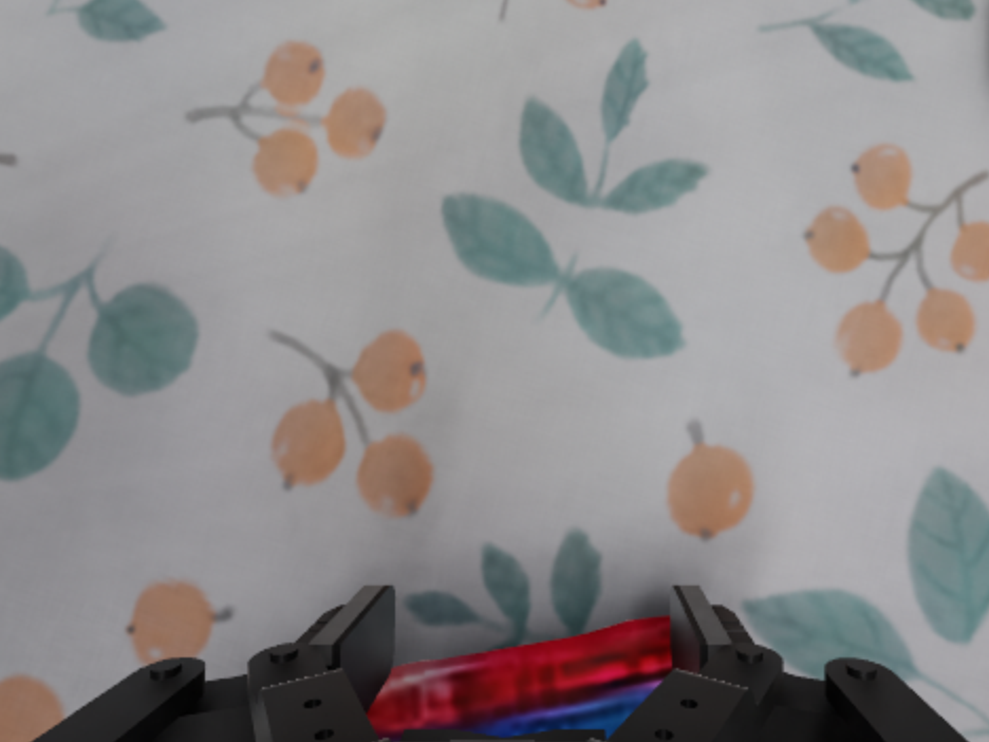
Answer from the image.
Tell me which way, left or right, the TCP should go for the spot at column 668, row 210.
Answer: I'd say right.
please estimate depth for the spot at column 497, row 409
Report lengths in centimetres.
Answer: 18.2 centimetres, roughly.
With 3 centimetres more along my pointing direction, would I still be short of the spot at column 668, row 210?
Answer: No
lateral offset of the spot at column 497, row 409 from the gripper fingers in centimetres?
Answer: Probably 1.2 centimetres to the left.
